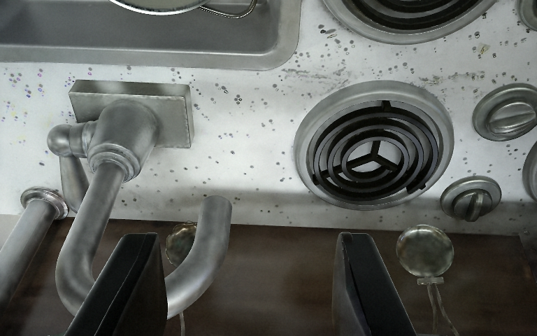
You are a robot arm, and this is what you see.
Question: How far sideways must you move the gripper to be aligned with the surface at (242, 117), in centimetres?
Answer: left 1.8 centimetres

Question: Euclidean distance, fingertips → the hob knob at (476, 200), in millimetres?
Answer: 360 millimetres

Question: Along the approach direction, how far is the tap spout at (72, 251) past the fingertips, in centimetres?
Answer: 13.7 centimetres

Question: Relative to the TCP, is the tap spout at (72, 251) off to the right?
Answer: no

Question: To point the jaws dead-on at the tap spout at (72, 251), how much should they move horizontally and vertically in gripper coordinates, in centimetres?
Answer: left 10.6 centimetres and down 8.4 centimetres

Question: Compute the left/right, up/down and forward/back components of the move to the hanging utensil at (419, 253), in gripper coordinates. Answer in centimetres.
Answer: right 12.6 centimetres, down 14.7 centimetres and forward 23.3 centimetres

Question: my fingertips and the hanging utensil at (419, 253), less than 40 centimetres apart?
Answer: yes

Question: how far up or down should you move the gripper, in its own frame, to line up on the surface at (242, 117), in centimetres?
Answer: down 4.7 centimetres

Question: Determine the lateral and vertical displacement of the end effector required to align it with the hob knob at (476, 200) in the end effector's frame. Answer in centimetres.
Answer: right 18.9 centimetres and down 12.3 centimetres

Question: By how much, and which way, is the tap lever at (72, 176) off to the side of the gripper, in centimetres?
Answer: left 14.8 centimetres

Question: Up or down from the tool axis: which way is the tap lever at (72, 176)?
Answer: down

